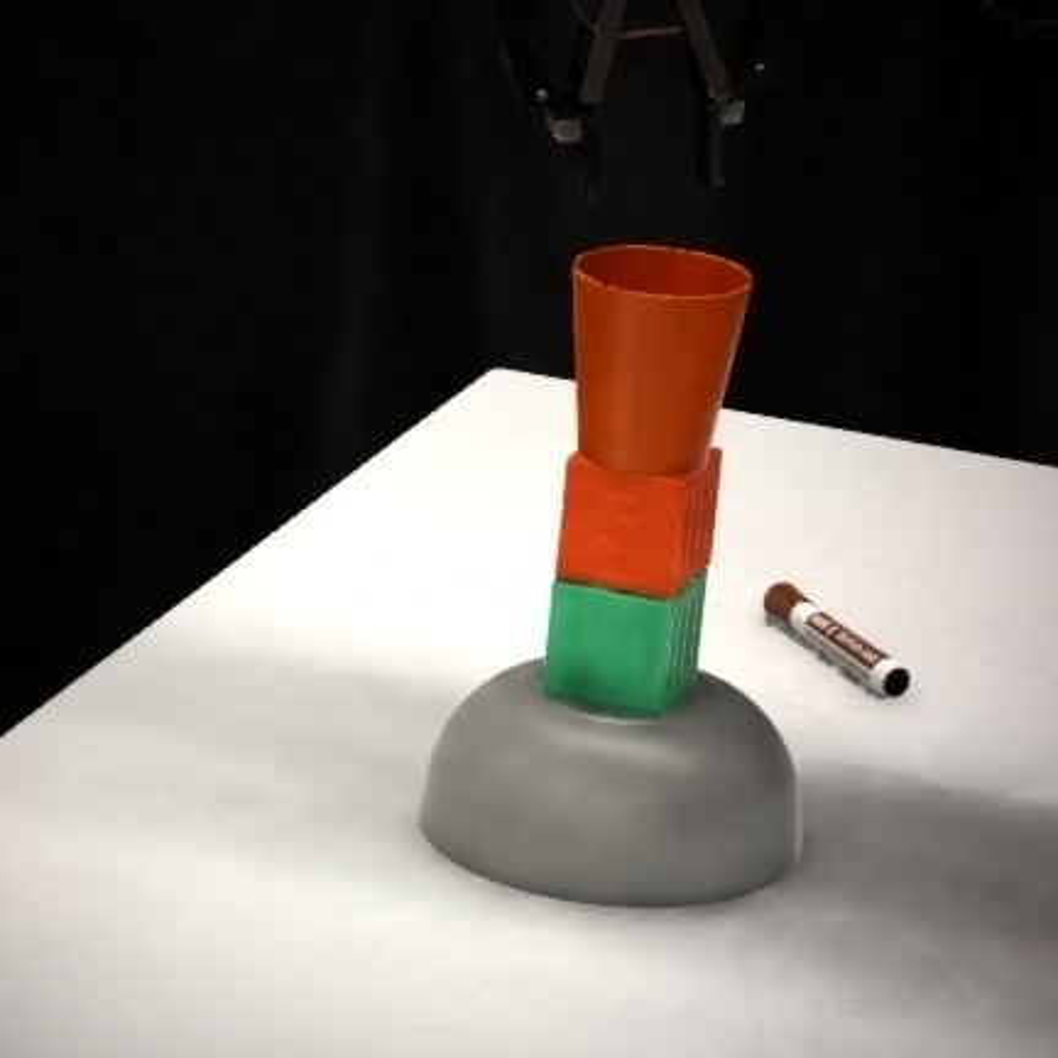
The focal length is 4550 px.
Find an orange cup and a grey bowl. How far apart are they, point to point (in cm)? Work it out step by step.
Orange cup: pixel (635, 371), depth ≈ 192.3 cm
Grey bowl: pixel (606, 814), depth ≈ 194.6 cm
Gap across the image ≈ 18.9 cm
Depth gap = 194.6 - 192.3 = 2.3 cm
Total distance = √(gap across the image² + depth gap²) = √(18.9² + 2.3²) = 19.0 cm
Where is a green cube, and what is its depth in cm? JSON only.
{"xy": [584, 647], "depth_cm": 197.7}
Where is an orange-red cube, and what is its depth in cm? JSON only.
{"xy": [664, 547], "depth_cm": 195.3}
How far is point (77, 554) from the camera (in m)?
3.097
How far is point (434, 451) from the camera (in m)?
2.533
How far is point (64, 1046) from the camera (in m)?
1.781
